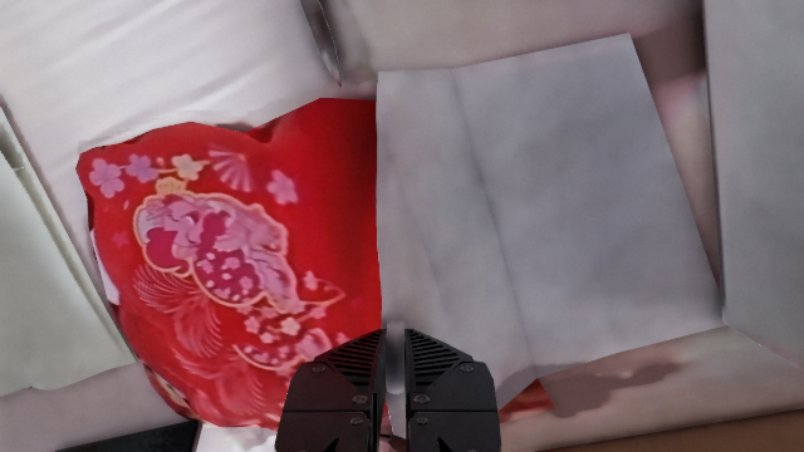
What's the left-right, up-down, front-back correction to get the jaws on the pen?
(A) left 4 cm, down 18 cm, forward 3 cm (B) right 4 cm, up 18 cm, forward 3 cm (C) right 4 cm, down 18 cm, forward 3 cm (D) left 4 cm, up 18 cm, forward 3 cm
(D)

